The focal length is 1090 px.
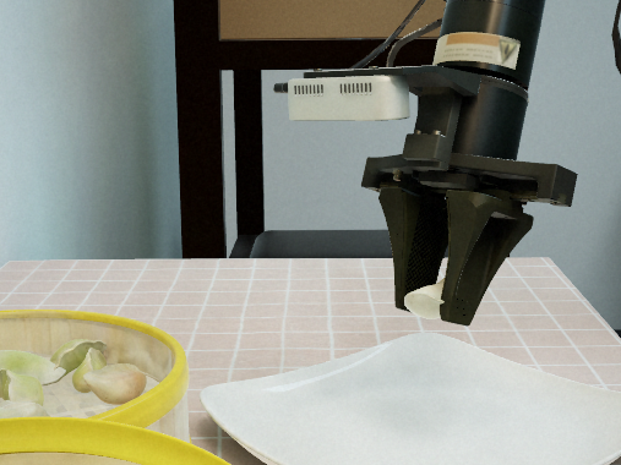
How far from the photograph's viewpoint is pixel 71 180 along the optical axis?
152.5 centimetres

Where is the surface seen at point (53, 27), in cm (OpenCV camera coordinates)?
(-33.6, -26.8, 142.9)

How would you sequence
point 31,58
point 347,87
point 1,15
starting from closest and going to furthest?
point 347,87, point 1,15, point 31,58

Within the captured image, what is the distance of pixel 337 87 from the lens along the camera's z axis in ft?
1.967

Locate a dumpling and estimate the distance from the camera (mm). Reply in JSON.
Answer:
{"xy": [419, 306], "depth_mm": 614}

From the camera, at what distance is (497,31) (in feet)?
2.023

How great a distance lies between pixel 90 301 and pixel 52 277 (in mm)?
115

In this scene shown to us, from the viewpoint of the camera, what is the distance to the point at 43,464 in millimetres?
489

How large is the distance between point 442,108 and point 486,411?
0.228 meters

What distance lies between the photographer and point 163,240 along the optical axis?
2352mm

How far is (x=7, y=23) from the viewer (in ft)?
4.031

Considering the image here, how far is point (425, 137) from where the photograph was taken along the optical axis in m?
0.610

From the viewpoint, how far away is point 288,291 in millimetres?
1076

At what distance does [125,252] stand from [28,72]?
0.648 m

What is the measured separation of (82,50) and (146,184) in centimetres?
56.8

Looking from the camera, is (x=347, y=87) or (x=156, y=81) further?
(x=156, y=81)

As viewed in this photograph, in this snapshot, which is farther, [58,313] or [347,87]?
[58,313]

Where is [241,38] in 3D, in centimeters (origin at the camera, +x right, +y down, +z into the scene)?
(-12.0, -33.8, 190.5)
